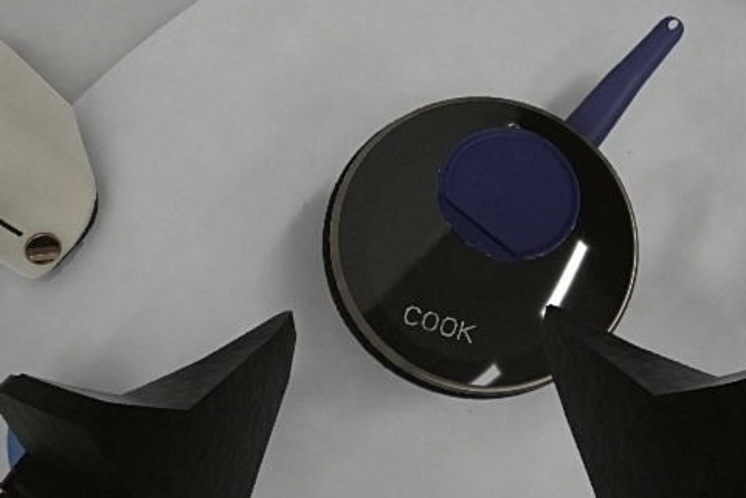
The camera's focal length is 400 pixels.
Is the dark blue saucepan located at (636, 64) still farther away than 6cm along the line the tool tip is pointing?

Yes

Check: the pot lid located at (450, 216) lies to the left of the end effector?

No

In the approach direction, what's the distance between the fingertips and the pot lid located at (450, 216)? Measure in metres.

0.046m

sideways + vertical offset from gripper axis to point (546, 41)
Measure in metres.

Right by 0.137m, up by 0.116m

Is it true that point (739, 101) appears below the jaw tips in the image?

No

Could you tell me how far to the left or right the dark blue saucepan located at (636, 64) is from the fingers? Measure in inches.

Right by 5.9in

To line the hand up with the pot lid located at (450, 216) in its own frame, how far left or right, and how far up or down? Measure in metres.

Right by 0.013m, up by 0.019m

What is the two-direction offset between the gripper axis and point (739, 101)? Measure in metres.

Right by 0.367m, up by 0.079m

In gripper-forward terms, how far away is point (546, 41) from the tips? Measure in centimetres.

29.3cm

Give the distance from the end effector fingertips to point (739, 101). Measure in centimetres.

45.0cm

